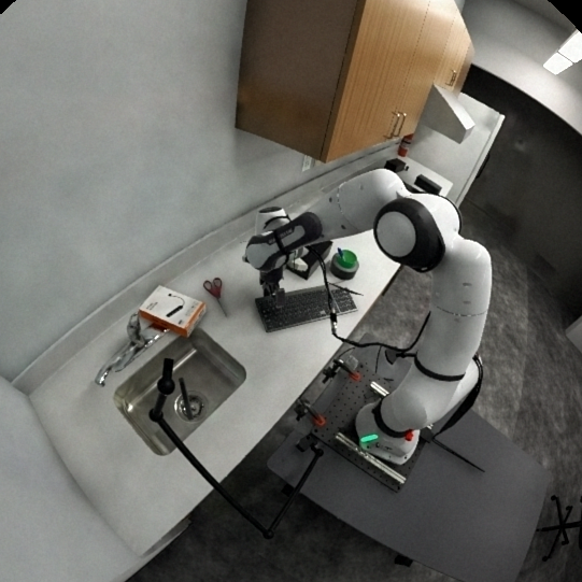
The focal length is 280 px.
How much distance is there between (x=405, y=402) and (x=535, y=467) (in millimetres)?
1077

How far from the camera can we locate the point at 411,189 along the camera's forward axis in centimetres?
184.7

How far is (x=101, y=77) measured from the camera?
37.6 centimetres

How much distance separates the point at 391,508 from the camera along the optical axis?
0.628 meters

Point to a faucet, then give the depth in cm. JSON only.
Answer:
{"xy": [110, 363], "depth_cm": 62.0}

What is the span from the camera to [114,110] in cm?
45.7

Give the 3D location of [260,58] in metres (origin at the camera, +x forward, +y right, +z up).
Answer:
(0.590, -0.076, 0.648)

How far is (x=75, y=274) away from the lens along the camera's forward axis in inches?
24.28

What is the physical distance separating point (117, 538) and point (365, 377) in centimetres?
90.8

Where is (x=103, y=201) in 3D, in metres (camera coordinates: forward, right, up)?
(0.584, -0.477, 0.238)

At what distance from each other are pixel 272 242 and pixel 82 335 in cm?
68.1

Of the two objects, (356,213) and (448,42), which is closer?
(356,213)

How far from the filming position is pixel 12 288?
0.446 m

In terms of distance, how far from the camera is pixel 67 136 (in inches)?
15.70

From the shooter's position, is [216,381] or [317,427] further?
[216,381]

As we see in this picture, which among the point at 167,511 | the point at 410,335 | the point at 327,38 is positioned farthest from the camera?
the point at 410,335

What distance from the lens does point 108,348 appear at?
772mm

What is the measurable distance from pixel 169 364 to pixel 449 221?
18.57 inches
